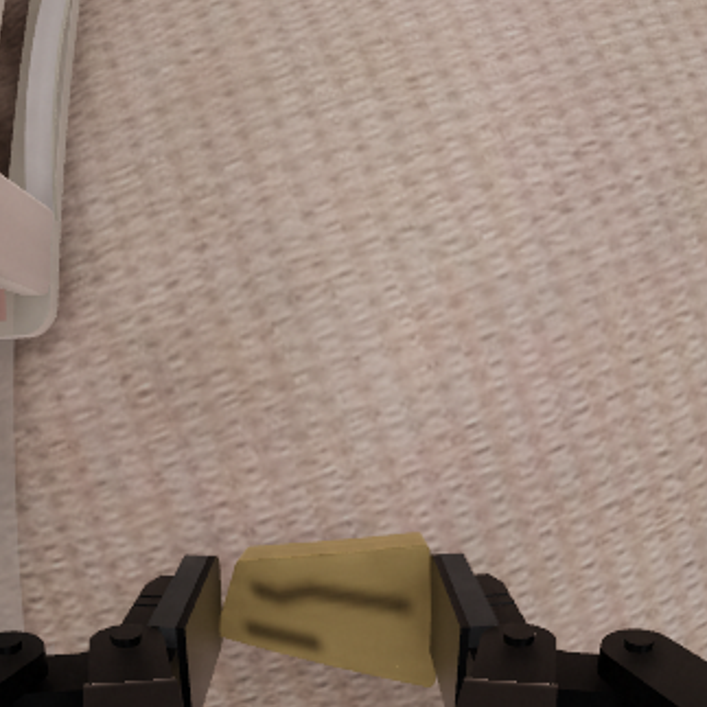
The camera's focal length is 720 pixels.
What's the z-distance of the spot at pixel (108, 502) from the camera?
(1) 333 mm
(2) 210 mm
(3) 132 mm
(4) 529 mm
Answer: 2
How far into the scene is the yellow block near (381, 578), counting from the camera?
(1) 72 mm
(2) 145 mm
Answer: 2
Next, the distance between the spot at pixel (508, 500) and the yellow block near (381, 578).
(1) 168 mm
(2) 19 mm
(3) 81 mm
(4) 40 mm
Answer: 3
Tell me the distance from the viewpoint to the spot at pixel (62, 497).
(1) 209 mm
(2) 99 mm
Answer: 1
